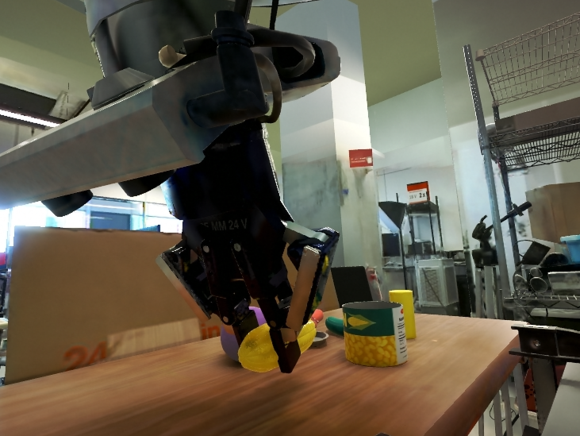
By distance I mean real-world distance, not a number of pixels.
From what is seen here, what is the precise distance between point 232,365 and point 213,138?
303 millimetres

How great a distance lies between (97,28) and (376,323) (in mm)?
311

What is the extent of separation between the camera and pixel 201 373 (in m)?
0.310

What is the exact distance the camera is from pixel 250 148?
175mm

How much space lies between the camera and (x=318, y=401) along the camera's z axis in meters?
0.238

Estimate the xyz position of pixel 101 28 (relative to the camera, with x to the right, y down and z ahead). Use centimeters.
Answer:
(-9.0, -9.0, 14.6)

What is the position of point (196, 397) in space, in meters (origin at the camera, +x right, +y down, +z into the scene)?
(-0.076, 0.146, 0.254)

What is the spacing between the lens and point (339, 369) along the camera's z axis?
0.305 meters

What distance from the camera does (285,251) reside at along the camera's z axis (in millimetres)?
682

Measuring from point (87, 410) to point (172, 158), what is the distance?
25.8 cm

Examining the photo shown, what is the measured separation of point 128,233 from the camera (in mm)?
446

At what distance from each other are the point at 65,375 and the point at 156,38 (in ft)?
1.154

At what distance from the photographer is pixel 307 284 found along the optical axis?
178 mm

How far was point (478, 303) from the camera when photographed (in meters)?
1.267

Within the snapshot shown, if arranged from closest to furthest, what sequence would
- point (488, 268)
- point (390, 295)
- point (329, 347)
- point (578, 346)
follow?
point (578, 346) → point (329, 347) → point (390, 295) → point (488, 268)

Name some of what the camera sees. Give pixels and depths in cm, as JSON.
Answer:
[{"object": "yellow corn toy", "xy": [259, 356], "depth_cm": 20.9}]

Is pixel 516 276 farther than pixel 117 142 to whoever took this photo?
Yes

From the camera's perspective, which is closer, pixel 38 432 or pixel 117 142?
pixel 117 142
